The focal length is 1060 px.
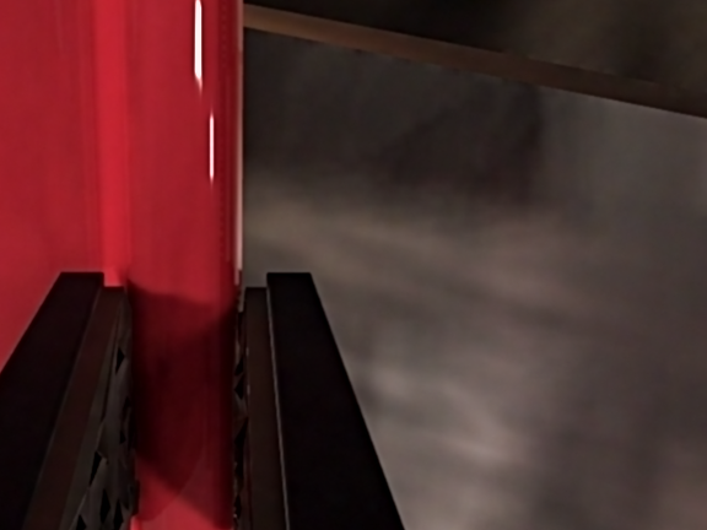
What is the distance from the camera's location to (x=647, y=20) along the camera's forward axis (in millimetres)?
319

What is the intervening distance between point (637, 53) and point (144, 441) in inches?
10.21

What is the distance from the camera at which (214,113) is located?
8.6cm

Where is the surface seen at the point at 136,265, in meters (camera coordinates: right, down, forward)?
(-0.019, 0.000, 0.092)

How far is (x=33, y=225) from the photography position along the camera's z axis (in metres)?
0.114

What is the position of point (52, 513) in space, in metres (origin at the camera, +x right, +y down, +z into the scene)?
(-0.018, 0.014, 0.061)

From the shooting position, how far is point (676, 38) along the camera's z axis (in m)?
0.319

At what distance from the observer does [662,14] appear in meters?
0.318

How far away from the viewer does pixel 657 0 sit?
317 mm

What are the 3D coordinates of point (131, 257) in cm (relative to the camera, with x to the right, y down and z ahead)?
(-2.0, -0.1, 9.3)

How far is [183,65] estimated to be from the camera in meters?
0.085

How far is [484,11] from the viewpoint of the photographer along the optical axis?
32.7cm

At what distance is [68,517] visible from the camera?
0.061 metres
